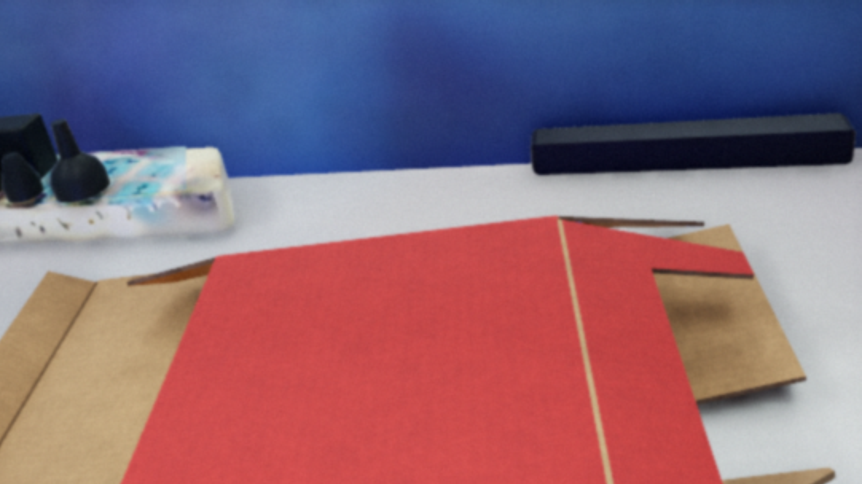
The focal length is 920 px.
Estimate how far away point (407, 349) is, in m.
0.355
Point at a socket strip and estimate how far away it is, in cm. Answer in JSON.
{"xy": [141, 207], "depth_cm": 61.5}
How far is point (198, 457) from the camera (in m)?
0.325
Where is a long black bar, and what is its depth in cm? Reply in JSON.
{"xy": [826, 145], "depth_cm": 53.5}
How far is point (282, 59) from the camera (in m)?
0.639
